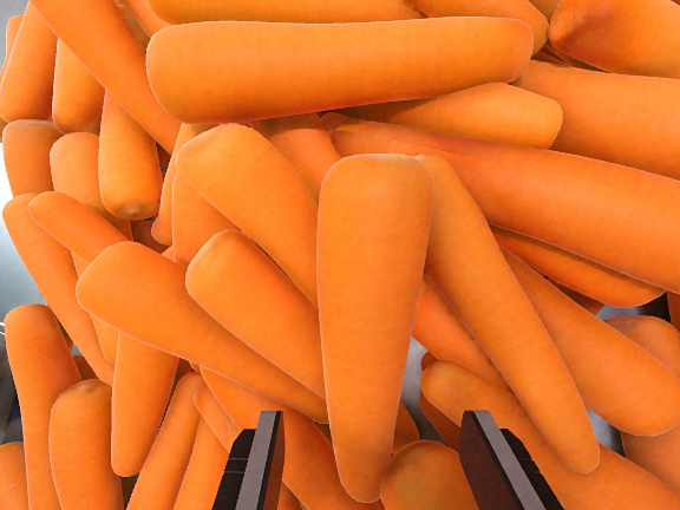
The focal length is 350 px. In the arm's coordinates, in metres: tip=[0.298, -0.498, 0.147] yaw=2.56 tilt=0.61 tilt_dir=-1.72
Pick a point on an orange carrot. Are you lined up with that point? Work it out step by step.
Orange carrot: pixel (555, 191)
Spot straight below the gripper: (390, 402)
Gap right in the image: about 0.073 m
Gap up in the image: about 0.091 m
Image right, in the arm's axes = (cos(yaw), sin(yaw)) = (cos(2.56), sin(2.56)) = (-0.836, 0.549)
Image up, in the arm's axes = (-sin(yaw), cos(yaw)) = (-0.549, -0.836)
Move = gap right * image right + gap up * image up = 0.073 * (-0.836, 0.549) + 0.091 * (-0.549, -0.836) = (-0.111, -0.036) m
New position = tip + move = (0.298, -0.498) + (-0.111, -0.036) = (0.187, -0.534) m
Distance to move = sqrt((-0.111)^2 + (-0.036)^2) = 0.117 m
Lined up (within 0.02 m)? 0.117 >= 0.02, so no
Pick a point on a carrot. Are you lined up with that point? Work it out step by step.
Carrot: pixel (446, 56)
Spot straight below the gripper: (390, 402)
Gap right in the image: about 0.033 m
Gap up in the image: about 0.152 m
Image right, in the arm's axes = (cos(yaw), sin(yaw)) = (cos(2.56), sin(2.56)) = (-0.836, 0.549)
Image up, in the arm's axes = (-sin(yaw), cos(yaw)) = (-0.549, -0.836)
Move = gap right * image right + gap up * image up = 0.033 * (-0.836, 0.549) + 0.152 * (-0.549, -0.836) = (-0.111, -0.109) m
New position = tip + move = (0.298, -0.498) + (-0.111, -0.109) = (0.187, -0.607) m
Distance to move = sqrt((-0.111)^2 + (-0.109)^2) = 0.156 m
Lined up (within 0.02 m)? 0.156 >= 0.02, so no
